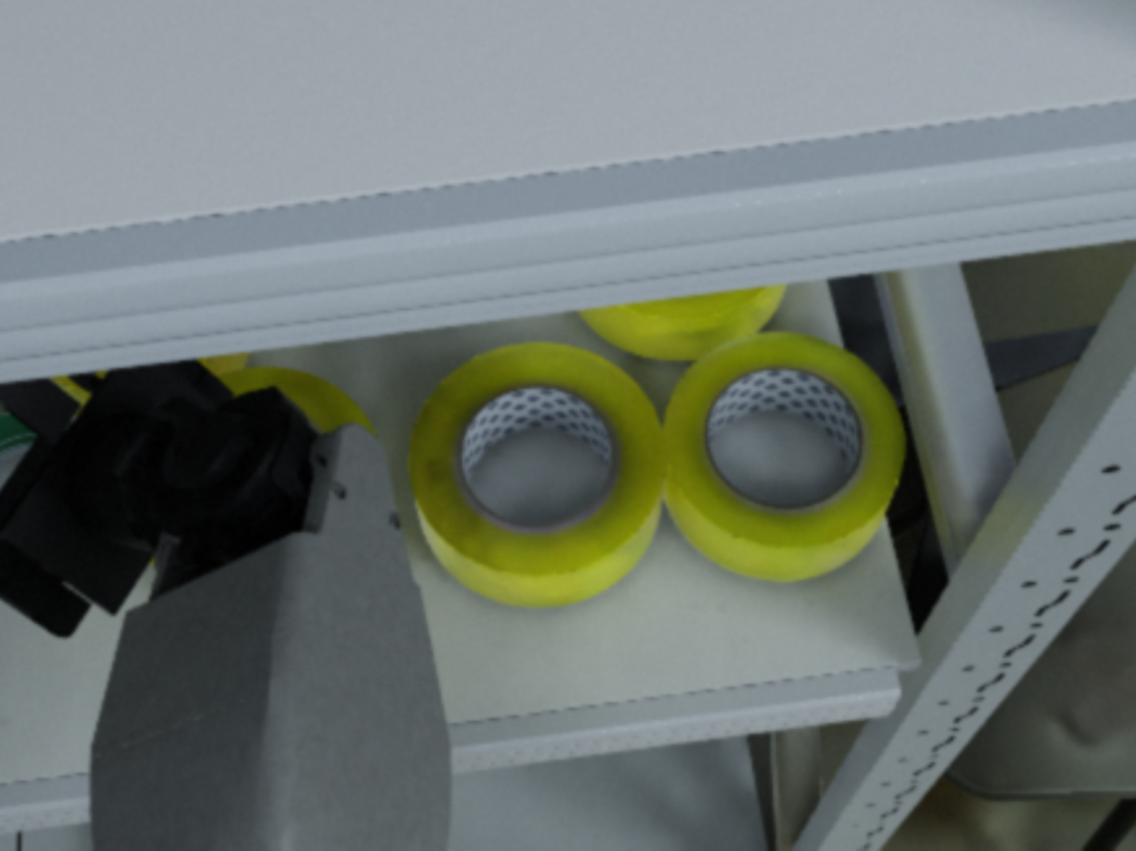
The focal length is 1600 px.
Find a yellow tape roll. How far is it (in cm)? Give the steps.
Position in the image: (536, 554)
Opposite edges: (536, 342), (536, 608)
Size in pixels = 608 - 342 = 266 px
Physical size ≈ 14.0 cm
Depth = focal length · physical size / size in pixels = 1600 · 14.0 / 266 = 84.2 cm
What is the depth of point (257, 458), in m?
0.570
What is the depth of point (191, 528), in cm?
57.2
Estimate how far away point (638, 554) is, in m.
0.833
